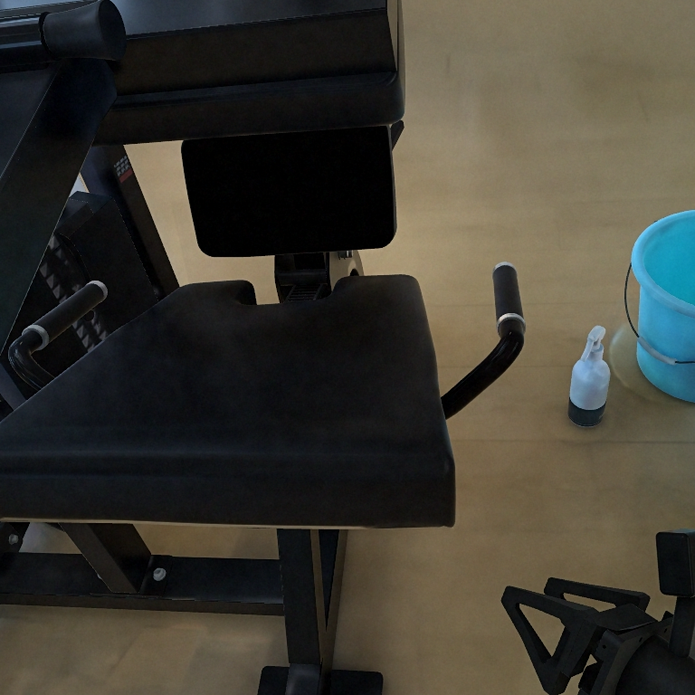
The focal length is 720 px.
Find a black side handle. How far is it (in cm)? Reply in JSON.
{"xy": [509, 316], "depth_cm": 82.6}
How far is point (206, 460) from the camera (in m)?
0.66
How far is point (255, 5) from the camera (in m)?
0.42
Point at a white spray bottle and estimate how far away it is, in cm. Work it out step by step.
Position in the image: (585, 413)
Edges: (570, 390), (607, 394)
Apparent span = sqrt((607 - 570)^2 + (394 - 390)^2) = 37 px
True span ≈ 6.8 cm
Distance = focal length * true span / apparent span = 720 * 6.8 / 37 = 132.3 cm
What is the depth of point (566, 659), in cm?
50.3
